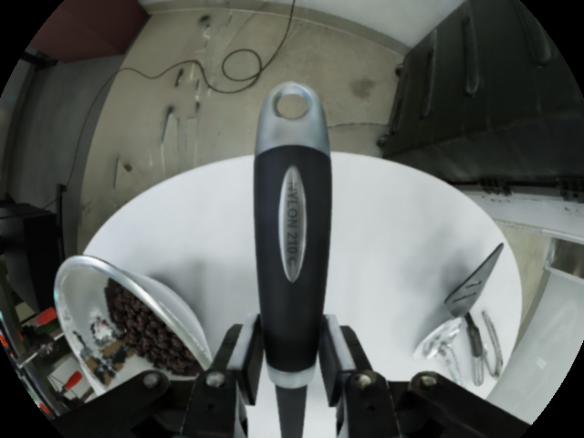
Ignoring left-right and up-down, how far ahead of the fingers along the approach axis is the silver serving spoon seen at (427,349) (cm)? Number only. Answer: 9.4
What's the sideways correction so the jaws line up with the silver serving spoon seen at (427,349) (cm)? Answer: right 17.0
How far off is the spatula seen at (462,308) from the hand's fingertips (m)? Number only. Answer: 0.217
